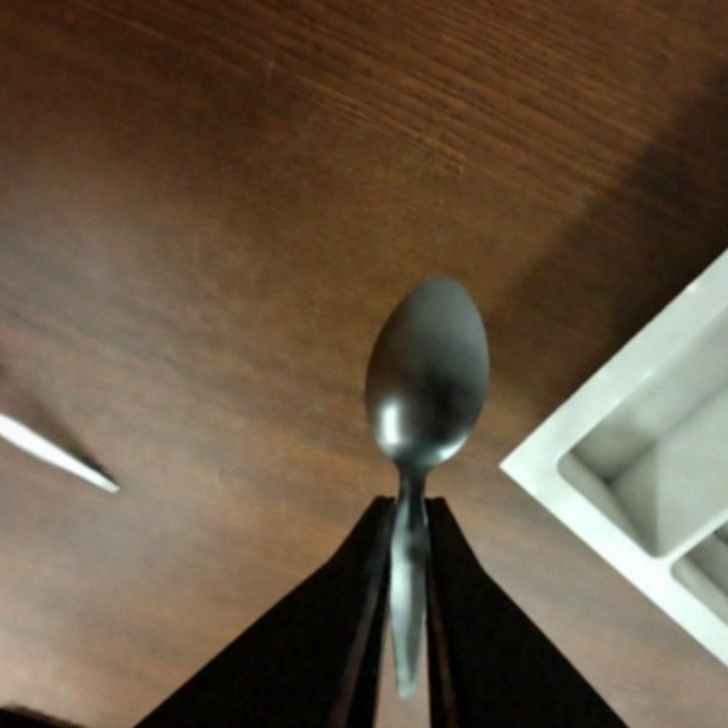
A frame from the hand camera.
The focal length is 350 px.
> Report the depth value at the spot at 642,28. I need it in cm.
15.5
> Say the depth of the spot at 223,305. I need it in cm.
21.0
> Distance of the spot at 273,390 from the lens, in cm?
21.4
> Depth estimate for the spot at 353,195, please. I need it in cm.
18.8
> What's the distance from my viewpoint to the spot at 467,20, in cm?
16.7
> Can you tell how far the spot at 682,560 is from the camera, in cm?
17.8
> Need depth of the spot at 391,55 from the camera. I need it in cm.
17.4
